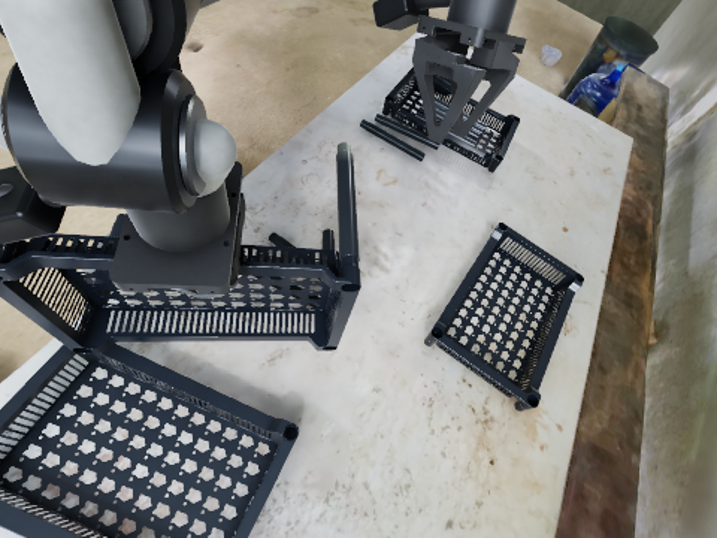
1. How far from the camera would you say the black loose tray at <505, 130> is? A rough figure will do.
~81 cm
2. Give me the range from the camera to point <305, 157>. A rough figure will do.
~68 cm
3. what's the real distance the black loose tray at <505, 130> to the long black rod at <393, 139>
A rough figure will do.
~28 cm
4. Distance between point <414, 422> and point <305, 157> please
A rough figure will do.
~46 cm
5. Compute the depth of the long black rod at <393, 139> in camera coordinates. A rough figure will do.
~72 cm
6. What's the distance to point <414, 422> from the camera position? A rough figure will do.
~48 cm
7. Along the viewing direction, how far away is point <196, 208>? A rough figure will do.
~22 cm
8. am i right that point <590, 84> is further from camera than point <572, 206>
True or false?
true
